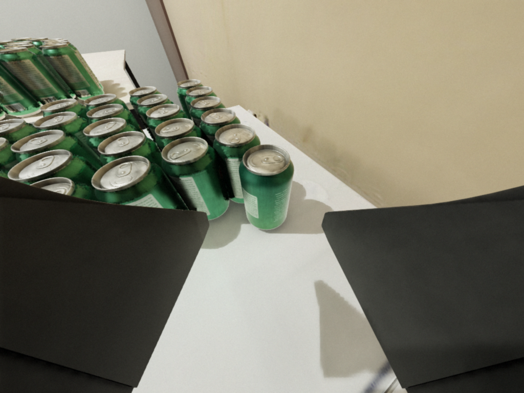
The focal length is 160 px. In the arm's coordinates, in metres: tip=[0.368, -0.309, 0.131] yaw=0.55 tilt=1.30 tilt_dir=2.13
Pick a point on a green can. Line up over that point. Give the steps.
Green can: at (268, 168)
Spot straight below the gripper: (266, 274)
Gap right in the image ≈ 0.004 m
Gap up in the image ≈ 0.079 m
Image right, in the arm's axes = (cos(yaw), sin(yaw)) = (cos(0.55), sin(0.55)) = (0.853, 0.523)
Image up, in the arm's axes = (-sin(yaw), cos(yaw)) = (-0.523, 0.853)
Move = gap right × image right + gap up × image up = 0.004 × (0.853, 0.523) + 0.079 × (-0.523, 0.853) = (-0.038, 0.069) m
Target = tip + move = (0.368, -0.309) + (-0.038, 0.069) = (0.330, -0.240) m
Distance to move = √((-0.038)² + 0.069²) = 0.079 m
Lined up before moving (within 0.02 m)? 0.079 ≥ 0.02, so no
